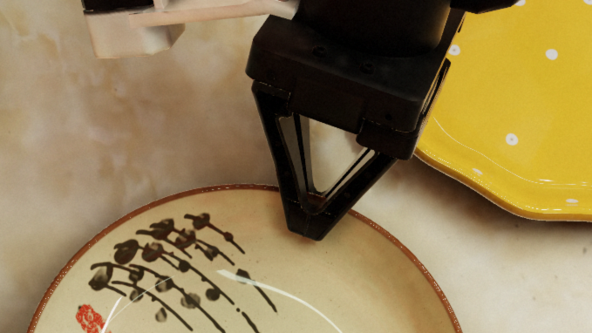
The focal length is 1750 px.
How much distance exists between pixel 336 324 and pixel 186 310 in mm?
61

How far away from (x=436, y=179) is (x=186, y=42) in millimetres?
125

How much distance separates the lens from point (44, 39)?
762 mm

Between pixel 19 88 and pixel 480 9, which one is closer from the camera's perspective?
pixel 480 9

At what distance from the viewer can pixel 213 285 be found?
709 mm

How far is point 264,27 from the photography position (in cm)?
63.1

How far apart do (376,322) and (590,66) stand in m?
0.15

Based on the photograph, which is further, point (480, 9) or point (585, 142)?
point (585, 142)

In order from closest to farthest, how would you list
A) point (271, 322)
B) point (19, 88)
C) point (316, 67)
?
point (316, 67) < point (271, 322) < point (19, 88)

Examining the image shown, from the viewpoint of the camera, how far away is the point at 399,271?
0.70 metres

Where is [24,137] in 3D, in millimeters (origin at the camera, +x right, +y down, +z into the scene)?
(-115, -12, 742)

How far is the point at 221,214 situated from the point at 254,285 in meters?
0.03

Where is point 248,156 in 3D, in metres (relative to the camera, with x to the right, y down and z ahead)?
(-0.020, -0.004, 0.743)

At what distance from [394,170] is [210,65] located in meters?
0.09

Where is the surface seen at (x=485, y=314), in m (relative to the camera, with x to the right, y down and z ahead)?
(0.078, 0.061, 0.718)

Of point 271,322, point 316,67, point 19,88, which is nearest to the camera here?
point 316,67

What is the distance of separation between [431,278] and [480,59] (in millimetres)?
117

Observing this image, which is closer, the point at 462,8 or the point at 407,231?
the point at 462,8

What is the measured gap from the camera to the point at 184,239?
0.71m

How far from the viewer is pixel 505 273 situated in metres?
0.73

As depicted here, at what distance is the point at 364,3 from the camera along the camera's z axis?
62.3cm

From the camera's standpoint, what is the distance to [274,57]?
0.62 metres

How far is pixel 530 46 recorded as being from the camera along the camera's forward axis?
2.490 ft
